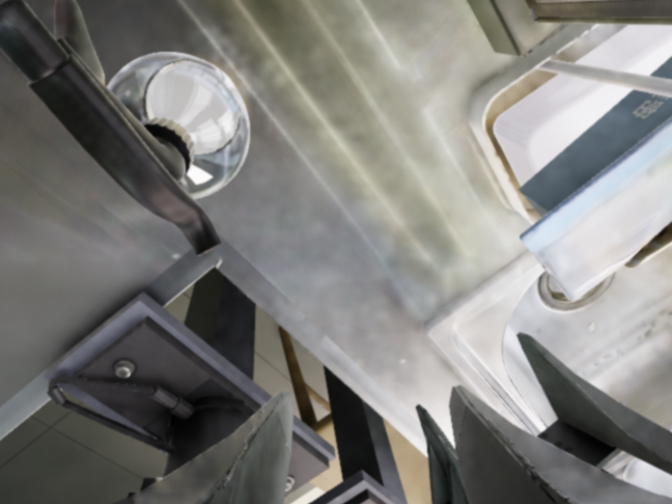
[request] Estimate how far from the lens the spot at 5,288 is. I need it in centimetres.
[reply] 33.4
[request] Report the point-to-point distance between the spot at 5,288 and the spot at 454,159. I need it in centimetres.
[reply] 32.7
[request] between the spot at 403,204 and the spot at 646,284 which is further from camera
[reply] spot at 646,284
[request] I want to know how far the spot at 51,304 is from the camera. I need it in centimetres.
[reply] 34.4
